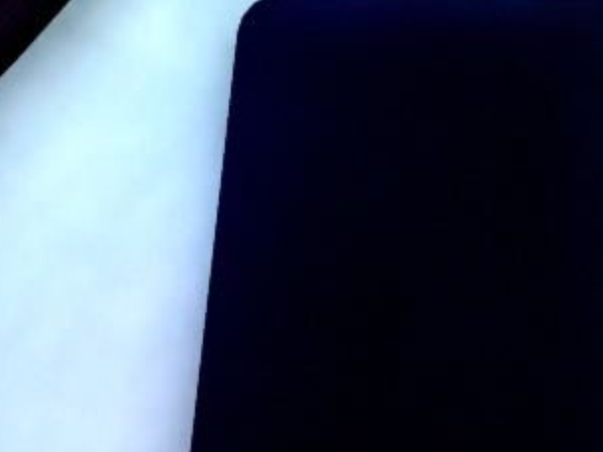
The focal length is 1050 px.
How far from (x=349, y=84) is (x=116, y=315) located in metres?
0.049

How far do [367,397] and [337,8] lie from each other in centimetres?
6.4

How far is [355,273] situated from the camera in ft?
0.497

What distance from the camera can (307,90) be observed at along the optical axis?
0.164 metres

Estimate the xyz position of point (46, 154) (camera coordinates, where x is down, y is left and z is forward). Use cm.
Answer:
(-1.1, 4.0, 17.1)

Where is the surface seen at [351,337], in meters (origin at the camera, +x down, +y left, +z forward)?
(0.016, -0.007, 0.148)

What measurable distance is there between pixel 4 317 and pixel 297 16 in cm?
6.4

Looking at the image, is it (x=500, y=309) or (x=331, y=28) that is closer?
(x=500, y=309)

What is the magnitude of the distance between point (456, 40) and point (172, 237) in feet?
0.177

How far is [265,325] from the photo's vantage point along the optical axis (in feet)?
0.494

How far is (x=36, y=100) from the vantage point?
0.175 metres

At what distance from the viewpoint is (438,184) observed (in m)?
0.155

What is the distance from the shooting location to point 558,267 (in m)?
0.148

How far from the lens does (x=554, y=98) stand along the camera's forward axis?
0.158m

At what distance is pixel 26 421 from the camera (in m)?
0.155

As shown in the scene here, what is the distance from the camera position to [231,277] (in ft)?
0.505

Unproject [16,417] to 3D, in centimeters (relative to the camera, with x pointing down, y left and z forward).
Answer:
(2.7, 4.0, 15.5)

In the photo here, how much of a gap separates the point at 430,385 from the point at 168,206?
5.0 centimetres

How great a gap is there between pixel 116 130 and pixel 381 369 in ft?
0.195
